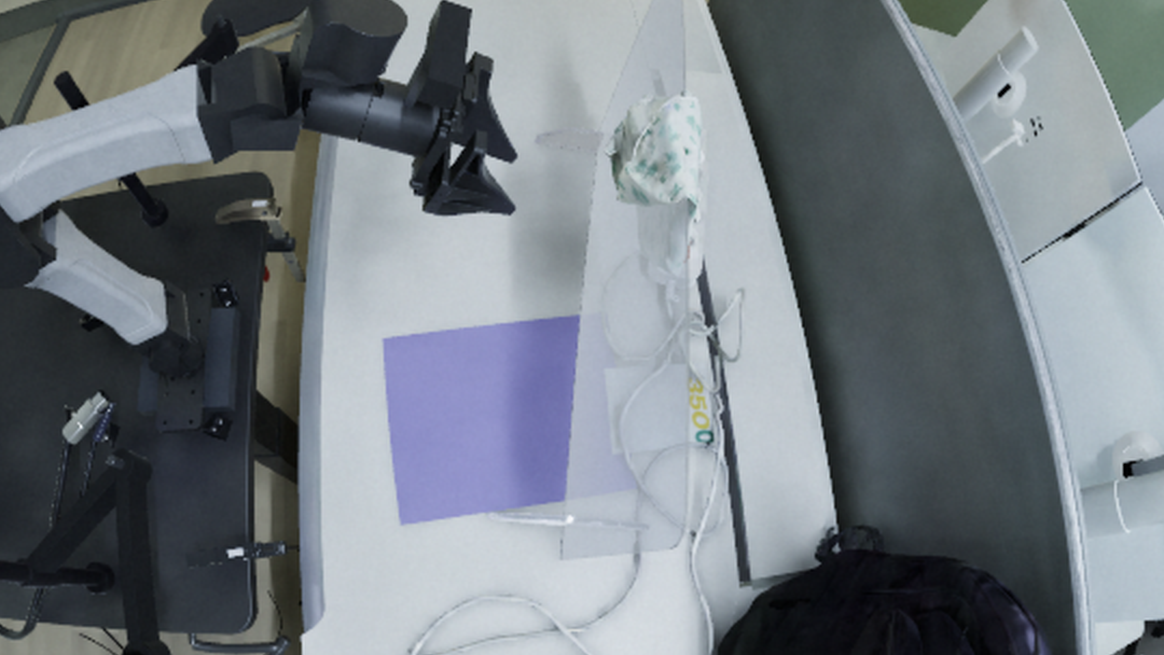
Distance of the green patterned cloth at x=660, y=151 from the lens? (Unit: cm) Just the number. Answer: 53.8
Judging by the image, how wide do you think the purple sheet at x=486, y=406 is? (Unit: cm) Just the number. Answer: 24.4
